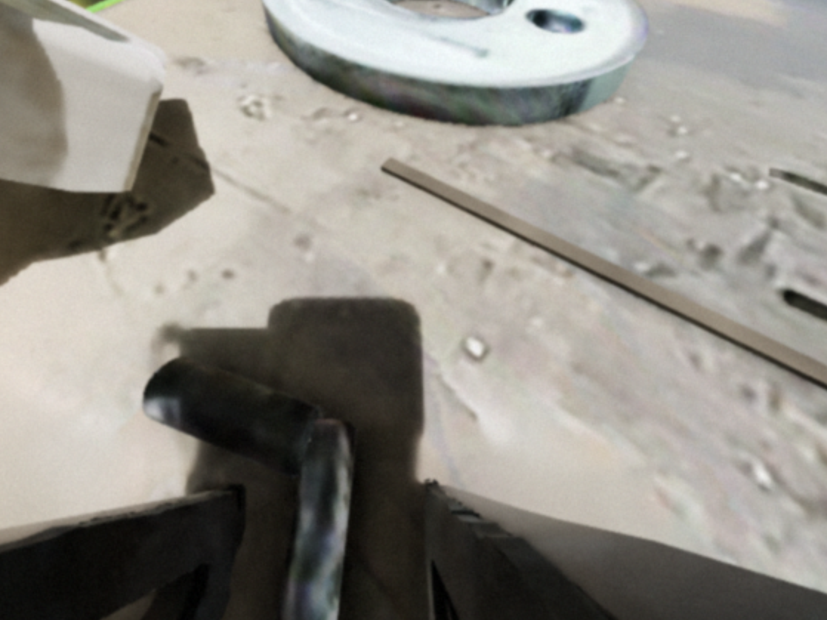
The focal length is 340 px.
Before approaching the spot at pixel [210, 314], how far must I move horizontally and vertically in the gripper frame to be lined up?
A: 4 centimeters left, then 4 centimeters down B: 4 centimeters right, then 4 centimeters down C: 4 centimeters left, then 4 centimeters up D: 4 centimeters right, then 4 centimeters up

C

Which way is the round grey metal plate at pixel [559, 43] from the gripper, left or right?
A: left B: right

B

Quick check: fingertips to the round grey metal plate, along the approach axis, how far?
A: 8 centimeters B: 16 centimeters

A

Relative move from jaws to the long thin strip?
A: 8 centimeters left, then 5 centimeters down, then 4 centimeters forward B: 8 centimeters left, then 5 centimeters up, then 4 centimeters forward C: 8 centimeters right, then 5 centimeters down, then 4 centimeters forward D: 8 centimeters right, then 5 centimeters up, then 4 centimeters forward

D

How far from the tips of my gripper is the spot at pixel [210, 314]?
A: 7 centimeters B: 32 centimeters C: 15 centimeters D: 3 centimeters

A

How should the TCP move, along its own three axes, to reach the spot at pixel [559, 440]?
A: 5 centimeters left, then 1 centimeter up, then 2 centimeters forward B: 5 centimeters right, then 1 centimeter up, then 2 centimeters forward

B

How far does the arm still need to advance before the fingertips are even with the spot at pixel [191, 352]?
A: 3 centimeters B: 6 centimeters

A

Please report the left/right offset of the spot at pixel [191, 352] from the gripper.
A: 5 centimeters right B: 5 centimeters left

B

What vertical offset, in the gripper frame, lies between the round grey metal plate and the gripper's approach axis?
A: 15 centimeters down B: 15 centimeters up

B

